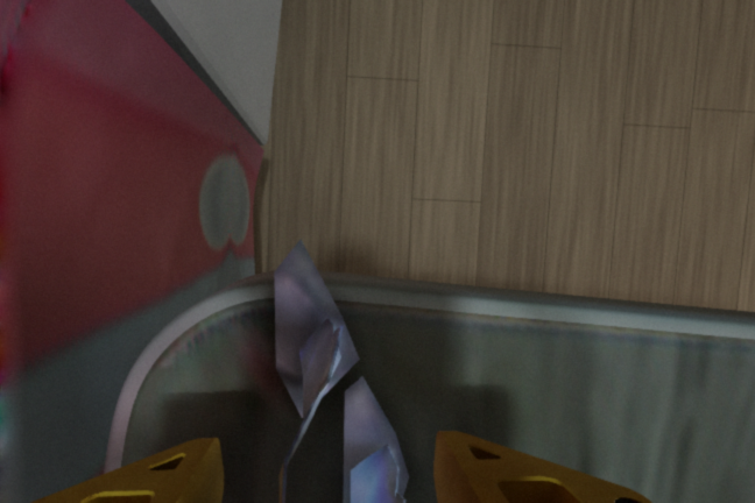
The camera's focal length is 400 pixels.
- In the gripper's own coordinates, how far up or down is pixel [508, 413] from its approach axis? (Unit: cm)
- The gripper's vertical error to pixel [508, 413], expressed in its own frame, is 2.0 centimetres down.
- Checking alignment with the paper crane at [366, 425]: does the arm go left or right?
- Right, that's it.
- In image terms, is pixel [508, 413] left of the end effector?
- no
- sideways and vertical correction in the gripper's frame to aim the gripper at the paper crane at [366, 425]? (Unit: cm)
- Move the gripper 1.1 centimetres right and 2.1 centimetres down.
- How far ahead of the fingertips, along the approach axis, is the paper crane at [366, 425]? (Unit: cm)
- Approx. 2.8 centimetres.
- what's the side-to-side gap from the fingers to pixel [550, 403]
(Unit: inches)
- For pixel [550, 403]: 2.7 inches right.
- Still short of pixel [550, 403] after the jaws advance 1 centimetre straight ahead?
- yes
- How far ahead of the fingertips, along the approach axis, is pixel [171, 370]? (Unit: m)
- Approx. 0.034 metres.
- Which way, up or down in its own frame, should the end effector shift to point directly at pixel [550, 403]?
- In the end effector's frame, pointing straight at pixel [550, 403] requires the gripper to move down.
